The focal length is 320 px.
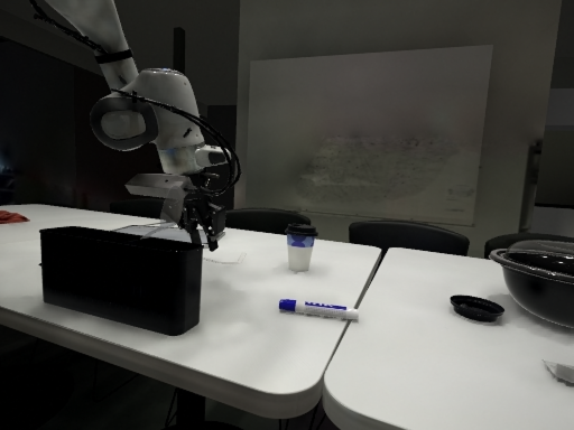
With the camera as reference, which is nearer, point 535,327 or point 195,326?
point 195,326

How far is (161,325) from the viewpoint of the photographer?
407 millimetres

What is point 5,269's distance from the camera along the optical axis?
2.062ft

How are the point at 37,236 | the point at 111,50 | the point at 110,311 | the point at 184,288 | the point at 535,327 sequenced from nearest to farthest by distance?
1. the point at 184,288
2. the point at 110,311
3. the point at 535,327
4. the point at 111,50
5. the point at 37,236

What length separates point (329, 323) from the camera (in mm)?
478

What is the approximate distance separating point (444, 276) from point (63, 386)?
62.16 inches

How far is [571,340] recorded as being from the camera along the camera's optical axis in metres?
0.48

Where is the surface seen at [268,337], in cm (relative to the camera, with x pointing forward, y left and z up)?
(42.1, 2.5, -16.3)

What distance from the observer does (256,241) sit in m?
1.10

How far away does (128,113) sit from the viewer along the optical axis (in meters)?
0.52

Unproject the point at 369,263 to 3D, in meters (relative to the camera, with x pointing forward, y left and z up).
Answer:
(0.879, -0.228, -0.135)

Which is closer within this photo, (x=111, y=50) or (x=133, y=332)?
(x=133, y=332)

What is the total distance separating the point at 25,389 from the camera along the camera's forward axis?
4.345 feet

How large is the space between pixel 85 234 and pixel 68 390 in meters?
1.24

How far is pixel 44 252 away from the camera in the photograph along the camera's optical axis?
469 millimetres

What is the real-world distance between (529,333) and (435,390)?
0.27 m

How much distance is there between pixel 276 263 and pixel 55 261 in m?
0.47

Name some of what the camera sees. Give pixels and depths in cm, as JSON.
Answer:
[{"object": "black lid", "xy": [478, 307], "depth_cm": 58.1}, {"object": "blue white marker", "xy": [305, 307], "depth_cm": 50.0}, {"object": "black container", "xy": [129, 293], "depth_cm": 42.0}, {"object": "paper coffee cup", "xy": [303, 258], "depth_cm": 74.2}]
